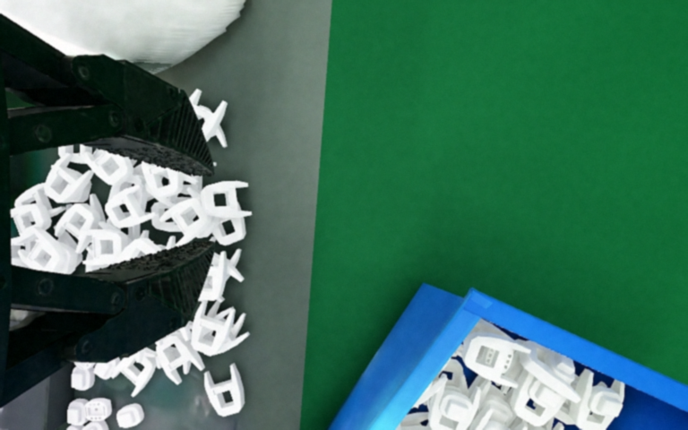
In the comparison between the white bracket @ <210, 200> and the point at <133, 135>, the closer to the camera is the point at <133, 135>.
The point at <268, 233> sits 0.245 m from the camera.
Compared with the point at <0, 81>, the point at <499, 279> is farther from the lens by 0.164 m.
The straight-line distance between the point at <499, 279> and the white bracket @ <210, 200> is 0.183 m.
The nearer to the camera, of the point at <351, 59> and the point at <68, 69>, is the point at <68, 69>.
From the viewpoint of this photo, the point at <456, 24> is 0.229 m away.
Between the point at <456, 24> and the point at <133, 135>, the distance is 0.198 m.
